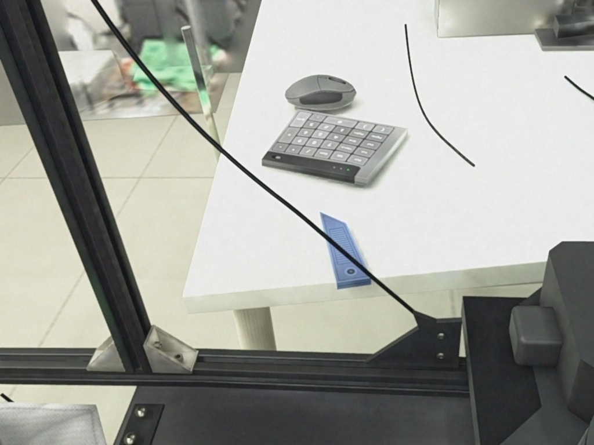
Operator: closer to camera: the mouse at (321, 96) or the spot at (49, 375)?
Robot: spot at (49, 375)
Operator: Compute the norm of the vector from the mouse at (321, 96) to the keypad at (364, 150). [centimeters]
Robot: 12.8
Operator: Is the spot at (565, 403) at a shallower depth than the cable at (460, 154)?
Robot: Yes.
Operator: How far away from the viewer does the keypad at (364, 150) sit (centimeters)?
Robot: 69.0
